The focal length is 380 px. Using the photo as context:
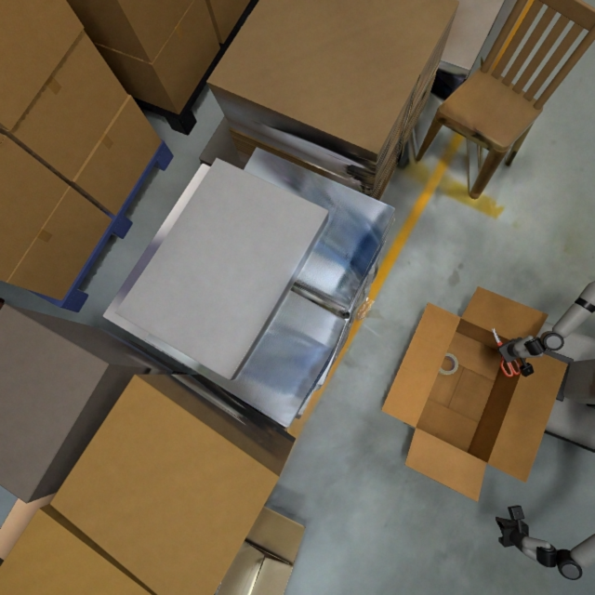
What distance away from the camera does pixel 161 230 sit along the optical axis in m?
2.08

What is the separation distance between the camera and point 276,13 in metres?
1.68

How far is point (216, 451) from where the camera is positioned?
112.7cm

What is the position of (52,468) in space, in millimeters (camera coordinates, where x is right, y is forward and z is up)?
(-752, 1173, -524)

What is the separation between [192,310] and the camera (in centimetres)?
142.2

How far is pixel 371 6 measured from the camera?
164.3 centimetres

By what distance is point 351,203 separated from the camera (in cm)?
156.4

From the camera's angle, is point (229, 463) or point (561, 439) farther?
point (561, 439)

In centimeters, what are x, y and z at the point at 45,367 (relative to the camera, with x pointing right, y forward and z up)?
(-80.7, 122.1, -22.4)

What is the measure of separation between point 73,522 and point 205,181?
4.042 ft

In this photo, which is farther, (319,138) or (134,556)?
(319,138)

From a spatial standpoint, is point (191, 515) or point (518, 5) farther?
point (518, 5)

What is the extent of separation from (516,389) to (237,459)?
1244 mm

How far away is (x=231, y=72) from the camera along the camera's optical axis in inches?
63.81

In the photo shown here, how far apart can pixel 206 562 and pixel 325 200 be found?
1.30m

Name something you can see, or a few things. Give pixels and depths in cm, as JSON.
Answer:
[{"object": "brown carton", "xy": [181, 511], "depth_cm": 109.5}, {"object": "brown wooden furniture", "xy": [490, 106], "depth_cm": 181.5}]

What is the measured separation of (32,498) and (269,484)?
720 mm

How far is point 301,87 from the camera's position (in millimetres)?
1574
